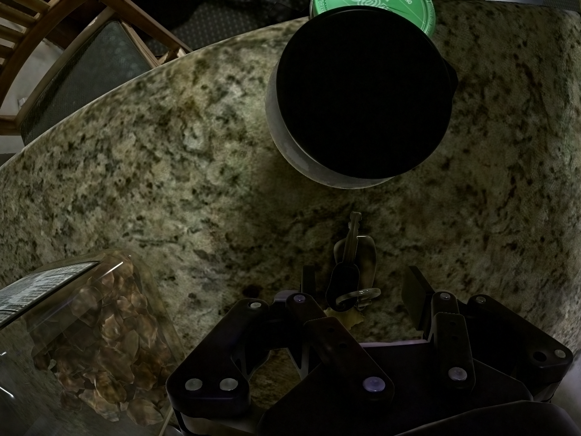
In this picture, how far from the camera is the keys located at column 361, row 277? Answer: About 17.3cm.
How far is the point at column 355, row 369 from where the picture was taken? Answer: About 7.2cm.
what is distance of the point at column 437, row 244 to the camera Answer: About 17.1cm.
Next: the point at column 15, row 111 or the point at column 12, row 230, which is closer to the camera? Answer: The point at column 12, row 230.
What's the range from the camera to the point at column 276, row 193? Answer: About 16.7cm.
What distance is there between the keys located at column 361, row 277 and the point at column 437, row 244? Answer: About 5.4cm.
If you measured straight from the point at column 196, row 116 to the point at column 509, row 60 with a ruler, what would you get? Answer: About 21.1cm.
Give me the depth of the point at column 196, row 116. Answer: About 15.8cm.
